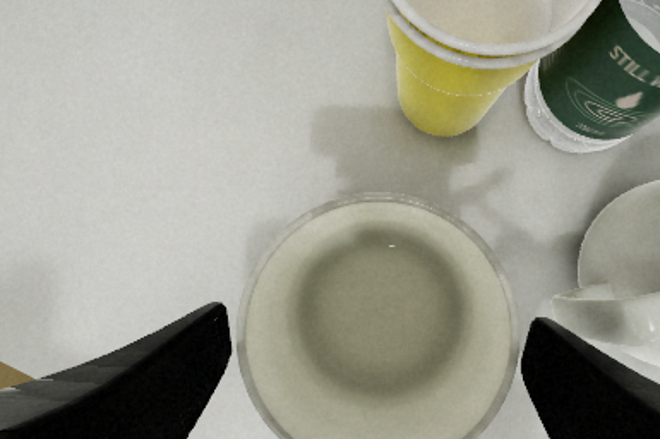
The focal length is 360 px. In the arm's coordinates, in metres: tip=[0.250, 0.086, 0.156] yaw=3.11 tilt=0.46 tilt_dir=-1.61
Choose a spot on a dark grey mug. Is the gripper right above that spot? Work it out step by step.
Dark grey mug: at (367, 319)
Where the gripper would land: (381, 317)
Gap right in the image: about -0.007 m
Gap up in the image: about -0.001 m
Image right, in the arm's axes = (cos(yaw), sin(yaw)) = (cos(3.11), sin(3.11)) = (-1.000, 0.032)
Image up, in the arm's axes = (-sin(yaw), cos(yaw)) = (-0.032, -1.000)
Move = gap right * image right + gap up * image up = -0.007 * (-1.000, 0.032) + (-0.001) * (-0.032, -1.000) = (0.007, 0.001) m
Target = tip + move = (0.250, 0.086) + (0.007, 0.001) = (0.257, 0.087) m
Length of the move = sqrt(0.007^2 + 0.001^2) = 0.007 m
Lined up (within 0.02 m)? 0.007 < 0.02, so yes
